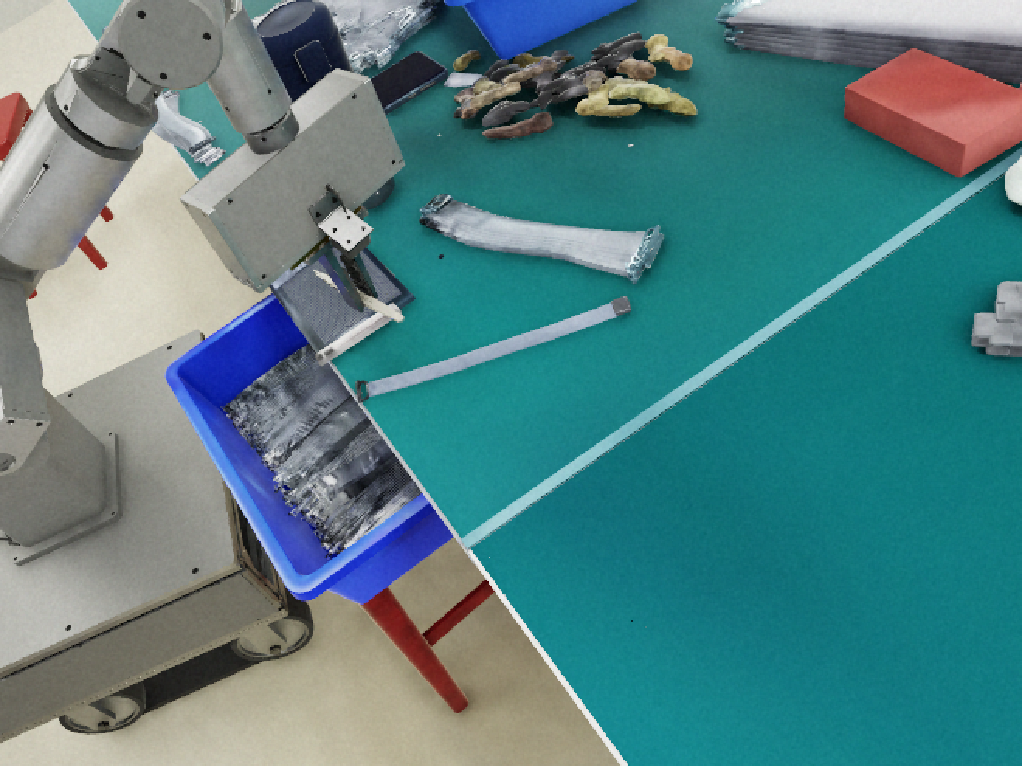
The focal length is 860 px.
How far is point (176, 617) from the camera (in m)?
1.23
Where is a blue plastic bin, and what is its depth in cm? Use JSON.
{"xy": [511, 19], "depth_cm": 97.3}
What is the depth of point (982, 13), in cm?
73.2
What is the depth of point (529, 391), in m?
0.71
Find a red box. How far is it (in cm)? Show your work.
Location: (898, 110)
Endpoints: (857, 80), (1015, 144)
Apparent span = sqrt((1015 - 857)**2 + (144 - 80)**2) = 170 px
Physical span ~ 13.3 cm
Depth = focal length * physical span / apparent span = 860 * 13.3 / 170 = 67.3 cm
